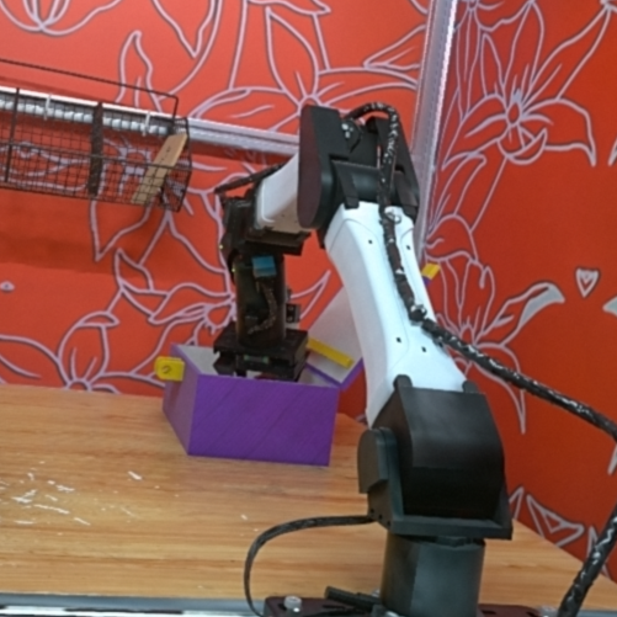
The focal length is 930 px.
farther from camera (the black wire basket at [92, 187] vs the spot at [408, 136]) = The spot at [408, 136].
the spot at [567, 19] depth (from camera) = 1.11 metres.
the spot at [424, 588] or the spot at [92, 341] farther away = The spot at [92, 341].
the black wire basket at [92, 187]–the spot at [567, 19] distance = 0.62 metres.
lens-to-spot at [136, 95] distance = 1.30 metres.
